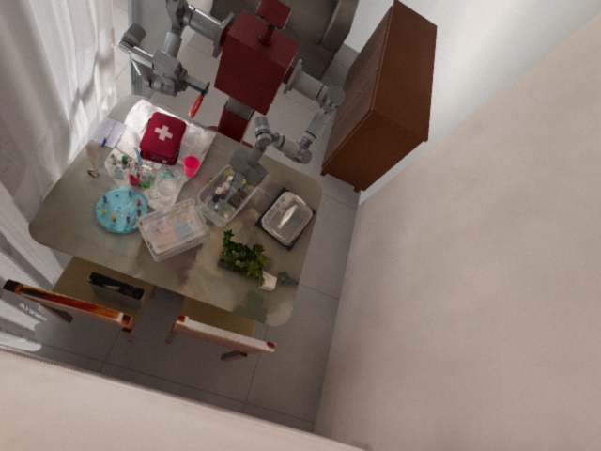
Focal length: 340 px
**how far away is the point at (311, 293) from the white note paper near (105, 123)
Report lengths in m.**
About 1.60 m.

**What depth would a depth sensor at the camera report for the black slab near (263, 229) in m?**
About 1.58 m.

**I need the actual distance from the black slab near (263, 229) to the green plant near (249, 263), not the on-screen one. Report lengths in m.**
About 0.21 m.

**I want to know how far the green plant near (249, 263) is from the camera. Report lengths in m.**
About 1.43 m.

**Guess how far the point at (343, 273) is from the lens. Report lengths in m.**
About 2.58 m.

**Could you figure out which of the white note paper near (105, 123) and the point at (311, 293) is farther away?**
The point at (311, 293).

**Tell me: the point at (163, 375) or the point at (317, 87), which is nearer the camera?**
The point at (317, 87).

